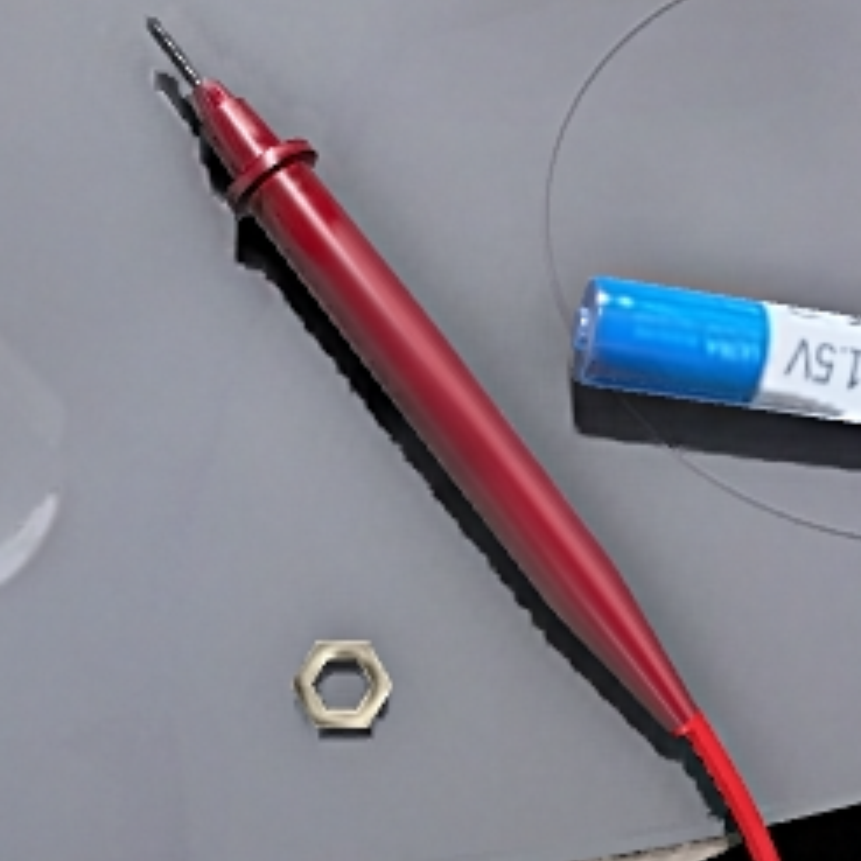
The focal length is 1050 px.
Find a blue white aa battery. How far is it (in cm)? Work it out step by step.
Pixel: (659, 337)
Edges: (753, 409), (769, 304)
Size in pixels = √((769 − 753)² + (409 − 304)²) = 106 px
Actual size ≈ 1.3 cm
Depth = focal length × actual size ÷ size in pixels = 1050 × 1.3 ÷ 106 = 12.9 cm
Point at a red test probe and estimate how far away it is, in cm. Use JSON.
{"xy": [341, 285], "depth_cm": 12.6}
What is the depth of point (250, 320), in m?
0.138
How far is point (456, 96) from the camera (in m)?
0.144
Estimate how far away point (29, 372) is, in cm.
13.6
